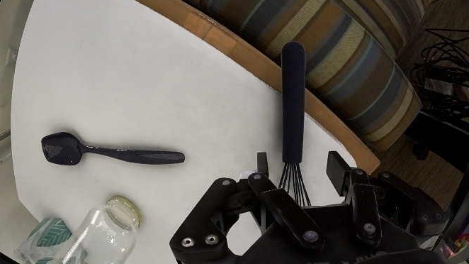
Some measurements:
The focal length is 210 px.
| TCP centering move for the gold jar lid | Left: 0.238 metres / down: 0.089 metres |
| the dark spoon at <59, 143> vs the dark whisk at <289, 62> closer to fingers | The dark whisk |
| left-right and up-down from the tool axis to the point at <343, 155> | Right: 0.071 metres / down: 0.023 metres |
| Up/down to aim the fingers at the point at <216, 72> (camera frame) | Up |
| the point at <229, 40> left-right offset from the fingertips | Left: 0.065 metres |
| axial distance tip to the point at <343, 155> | 0.059 metres |
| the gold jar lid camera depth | 0.252 metres |
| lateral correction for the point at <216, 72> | Left |
